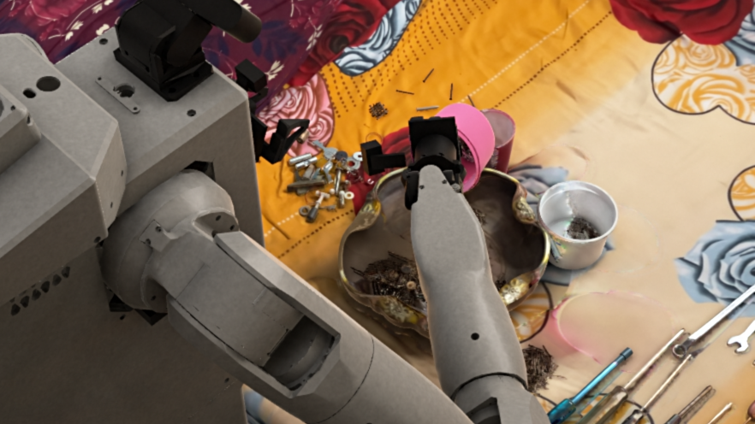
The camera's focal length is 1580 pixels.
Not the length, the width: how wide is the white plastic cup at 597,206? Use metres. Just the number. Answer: 0.11
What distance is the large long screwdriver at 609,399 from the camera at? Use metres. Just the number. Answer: 2.16
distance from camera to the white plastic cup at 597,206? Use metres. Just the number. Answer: 2.37
